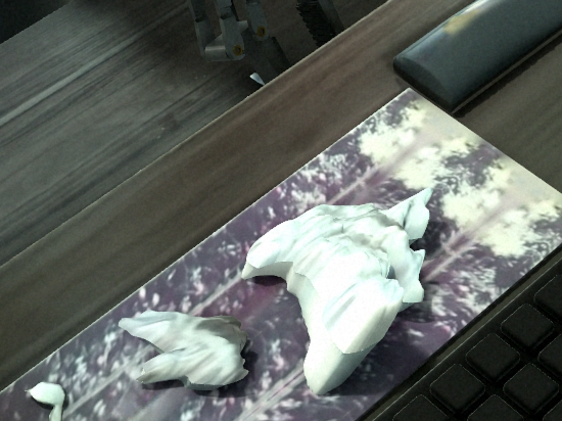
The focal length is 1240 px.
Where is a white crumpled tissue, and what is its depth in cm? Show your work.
Location: (209, 357)
Endpoints: (181, 380), (186, 313)
Size in the image = √((186 - 181)² + (380 - 313)²) = 67 px
Physical size ≈ 3.0 cm
Depth = focal length × physical size / size in the image = 1240 × 3.0 / 67 = 55.5 cm
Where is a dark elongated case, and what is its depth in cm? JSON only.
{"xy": [475, 48], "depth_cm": 62.5}
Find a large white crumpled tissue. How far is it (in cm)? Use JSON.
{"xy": [334, 259], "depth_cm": 54.2}
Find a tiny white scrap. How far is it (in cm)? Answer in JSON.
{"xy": [42, 390], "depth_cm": 52.9}
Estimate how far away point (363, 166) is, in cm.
60.3
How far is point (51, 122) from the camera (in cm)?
79.4
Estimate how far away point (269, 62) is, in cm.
70.7
